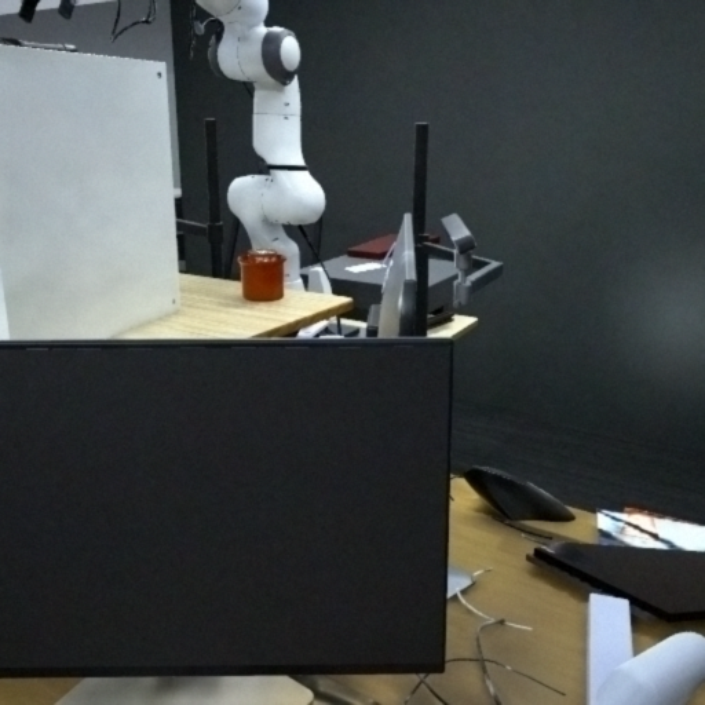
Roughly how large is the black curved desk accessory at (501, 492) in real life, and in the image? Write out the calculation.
Real size ≈ 17.8 cm
Opposite edges: (462, 473), (560, 521)
Size in pixels = √((560 - 462)² + (521 - 473)²) = 109 px
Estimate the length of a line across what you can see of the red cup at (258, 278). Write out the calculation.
Real size ≈ 7.7 cm
Opposite edges: (241, 278), (283, 278)
Size in pixels = 283 - 241 = 42 px
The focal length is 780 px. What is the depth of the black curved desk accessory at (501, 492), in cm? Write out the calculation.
Depth = focal length × real size / size in pixels = 780 × 17.8 / 109 = 127.4 cm
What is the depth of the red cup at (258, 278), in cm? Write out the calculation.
Depth = focal length × real size / size in pixels = 780 × 7.7 / 42 = 143.0 cm
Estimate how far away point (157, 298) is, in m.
1.309
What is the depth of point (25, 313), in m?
1.039
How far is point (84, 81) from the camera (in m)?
1.093
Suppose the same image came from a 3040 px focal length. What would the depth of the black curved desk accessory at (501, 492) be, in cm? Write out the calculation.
Depth = focal length × real size / size in pixels = 3040 × 17.8 / 109 = 496.4 cm
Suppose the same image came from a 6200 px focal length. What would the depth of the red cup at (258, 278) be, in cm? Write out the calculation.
Depth = focal length × real size / size in pixels = 6200 × 7.7 / 42 = 1136.7 cm
